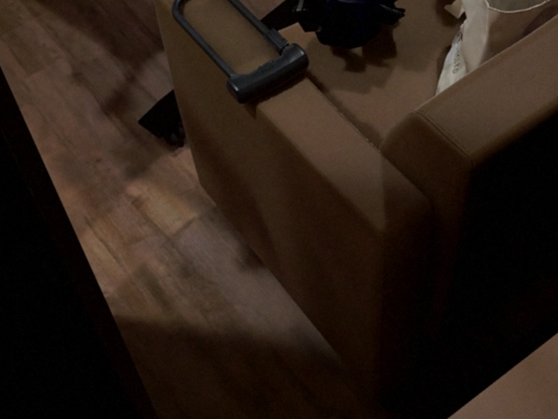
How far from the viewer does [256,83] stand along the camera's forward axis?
5.038 ft

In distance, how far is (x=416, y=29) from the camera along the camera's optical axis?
1.93 metres

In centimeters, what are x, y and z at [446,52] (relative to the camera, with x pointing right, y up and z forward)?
(33.2, 31.1, 189.2)

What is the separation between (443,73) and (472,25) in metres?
0.23

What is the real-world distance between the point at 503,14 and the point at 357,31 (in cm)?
36.9

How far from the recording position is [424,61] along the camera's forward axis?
6.145 ft

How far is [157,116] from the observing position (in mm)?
2377

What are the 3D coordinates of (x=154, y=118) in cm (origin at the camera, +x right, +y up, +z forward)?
(-30.5, 22.5, 237.7)

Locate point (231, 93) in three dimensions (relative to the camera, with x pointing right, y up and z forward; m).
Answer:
(-0.076, 0.188, 1.551)

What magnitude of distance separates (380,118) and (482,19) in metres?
0.32

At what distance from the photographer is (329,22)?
1.81 metres

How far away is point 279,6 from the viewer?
2.56 metres

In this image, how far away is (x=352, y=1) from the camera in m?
1.82

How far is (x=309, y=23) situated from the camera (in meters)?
1.76

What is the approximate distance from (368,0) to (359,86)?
6.54 inches

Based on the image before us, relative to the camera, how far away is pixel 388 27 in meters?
1.93

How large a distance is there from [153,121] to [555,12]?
109.5cm
